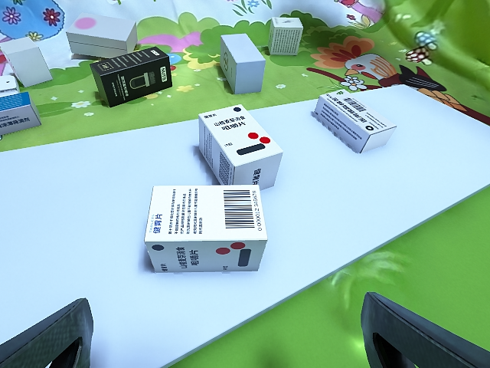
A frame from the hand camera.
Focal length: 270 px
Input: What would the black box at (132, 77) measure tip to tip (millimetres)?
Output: 89mm
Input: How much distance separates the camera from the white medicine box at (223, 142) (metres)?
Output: 0.200m
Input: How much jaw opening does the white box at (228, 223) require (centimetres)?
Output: 6.6cm
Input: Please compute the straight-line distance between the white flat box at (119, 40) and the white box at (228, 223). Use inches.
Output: 13.3in
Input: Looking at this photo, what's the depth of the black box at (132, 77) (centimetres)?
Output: 30.9cm
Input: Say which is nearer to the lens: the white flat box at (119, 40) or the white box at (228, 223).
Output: the white box
